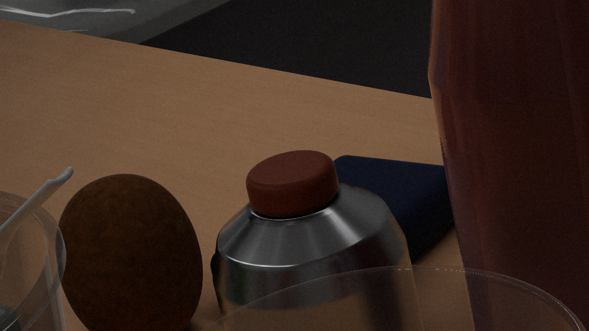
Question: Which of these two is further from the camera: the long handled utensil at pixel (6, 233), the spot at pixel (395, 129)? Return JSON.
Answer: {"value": "spot at pixel (395, 129)"}

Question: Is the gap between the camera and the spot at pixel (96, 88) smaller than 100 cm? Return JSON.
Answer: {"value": true}

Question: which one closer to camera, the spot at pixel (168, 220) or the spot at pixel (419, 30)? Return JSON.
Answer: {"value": "spot at pixel (168, 220)"}

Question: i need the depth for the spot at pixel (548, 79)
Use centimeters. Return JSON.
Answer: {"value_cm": 38.3}

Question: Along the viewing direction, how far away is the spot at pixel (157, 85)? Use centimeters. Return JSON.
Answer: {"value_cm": 78.5}

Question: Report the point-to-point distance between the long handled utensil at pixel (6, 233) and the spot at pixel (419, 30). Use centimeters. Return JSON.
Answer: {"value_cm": 100.7}

